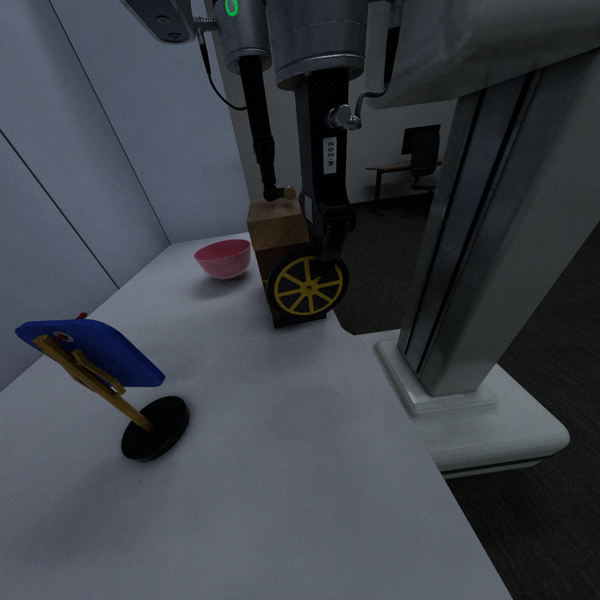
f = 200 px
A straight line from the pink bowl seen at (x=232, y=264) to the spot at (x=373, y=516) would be 0.481 metres long.
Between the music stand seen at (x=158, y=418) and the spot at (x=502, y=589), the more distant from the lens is the music stand seen at (x=158, y=418).
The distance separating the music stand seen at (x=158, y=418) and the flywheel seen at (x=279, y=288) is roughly 0.219 metres.
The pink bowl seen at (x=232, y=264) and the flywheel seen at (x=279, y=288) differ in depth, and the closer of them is the flywheel.
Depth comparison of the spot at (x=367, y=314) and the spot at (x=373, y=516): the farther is the spot at (x=367, y=314).
